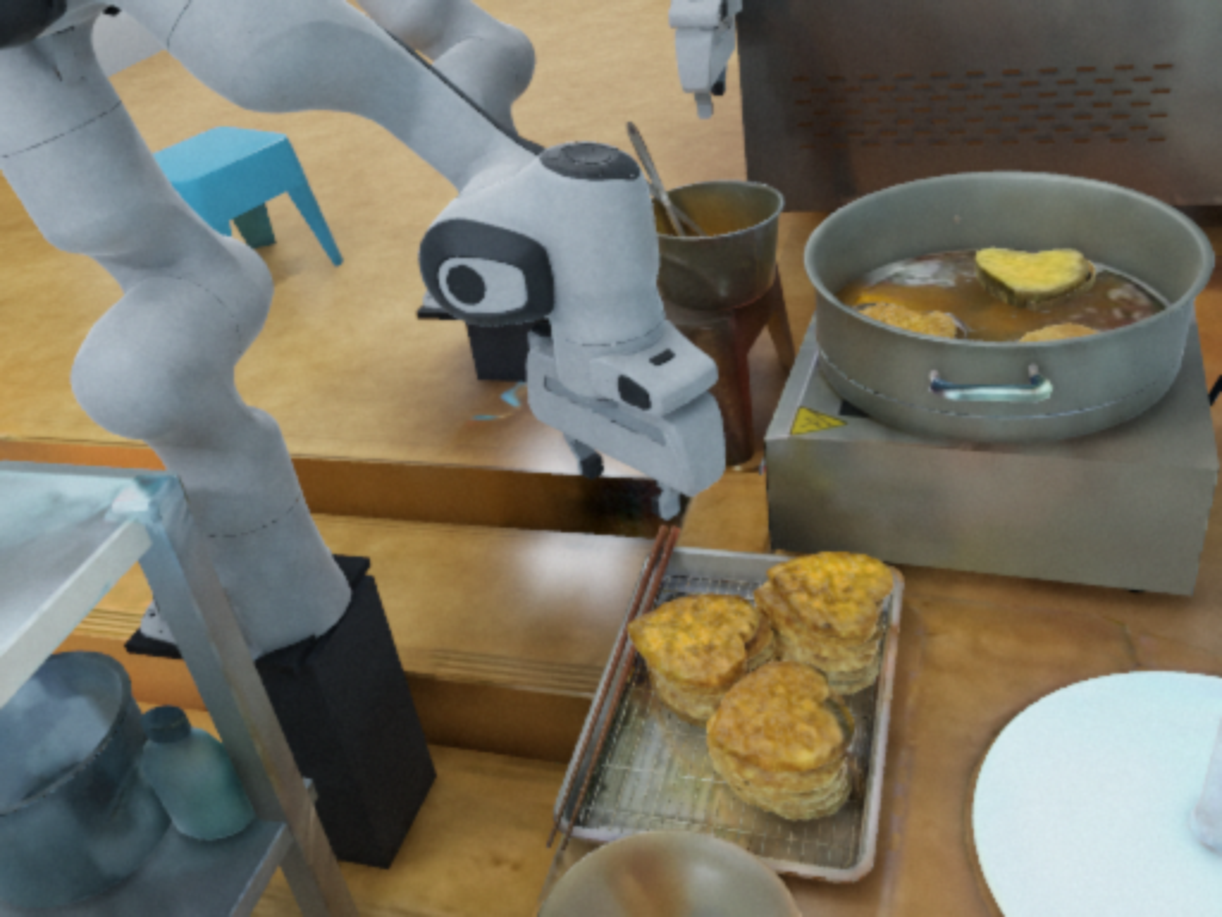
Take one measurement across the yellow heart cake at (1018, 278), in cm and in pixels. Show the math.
Physical span ≈ 12.4 cm
Edges: (976, 278), (1085, 278)
Apparent span = 1085 - 976 = 109 px
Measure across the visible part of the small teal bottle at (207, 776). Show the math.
Physical span ≈ 6.6 cm
Edges: (162, 800), (233, 764)
Apparent span = √((233 - 162)² + (800 - 764)²) = 80 px
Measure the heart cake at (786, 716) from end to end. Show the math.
Physical span ≈ 12.5 cm
Edges: (725, 694), (851, 740)
Apparent span = √((851 - 725)² + (740 - 694)²) = 134 px
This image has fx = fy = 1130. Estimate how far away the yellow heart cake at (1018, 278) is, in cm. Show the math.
Depth = focal length × physical span / apparent span = 1130 × 12.4 / 109 = 128.6 cm
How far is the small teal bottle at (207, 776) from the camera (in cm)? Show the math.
Depth = focal length × physical span / apparent span = 1130 × 6.6 / 80 = 93.2 cm
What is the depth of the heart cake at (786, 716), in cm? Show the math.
Depth = focal length × physical span / apparent span = 1130 × 12.5 / 134 = 105.4 cm
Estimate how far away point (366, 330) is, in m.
2.022
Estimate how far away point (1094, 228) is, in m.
1.382
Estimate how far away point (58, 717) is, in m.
1.060
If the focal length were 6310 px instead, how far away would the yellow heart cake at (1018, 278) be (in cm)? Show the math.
Depth = focal length × physical span / apparent span = 6310 × 12.4 / 109 = 717.8 cm
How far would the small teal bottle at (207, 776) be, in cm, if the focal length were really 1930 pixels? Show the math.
Depth = focal length × physical span / apparent span = 1930 × 6.6 / 80 = 159.2 cm
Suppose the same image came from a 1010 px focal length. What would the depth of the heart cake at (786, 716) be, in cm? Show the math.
Depth = focal length × physical span / apparent span = 1010 × 12.5 / 134 = 94.2 cm
